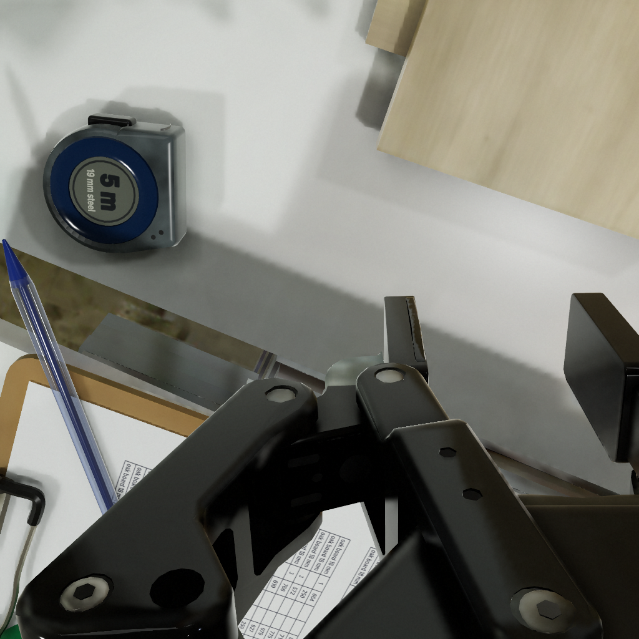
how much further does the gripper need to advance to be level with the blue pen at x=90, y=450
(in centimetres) About 7.3 centimetres
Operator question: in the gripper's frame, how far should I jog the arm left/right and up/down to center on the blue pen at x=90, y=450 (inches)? Left by 5.1 inches, down by 3.4 inches
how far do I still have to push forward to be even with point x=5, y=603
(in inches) About 3.2 inches
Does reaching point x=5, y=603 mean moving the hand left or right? Left
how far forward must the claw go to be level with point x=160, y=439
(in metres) About 0.079 metres
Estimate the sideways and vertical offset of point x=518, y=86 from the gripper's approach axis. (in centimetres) Right by 4.1 centimetres, up by 3.5 centimetres
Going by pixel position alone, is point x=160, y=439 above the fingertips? No
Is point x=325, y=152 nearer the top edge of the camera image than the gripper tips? Yes
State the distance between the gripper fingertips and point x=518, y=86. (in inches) About 7.9 inches
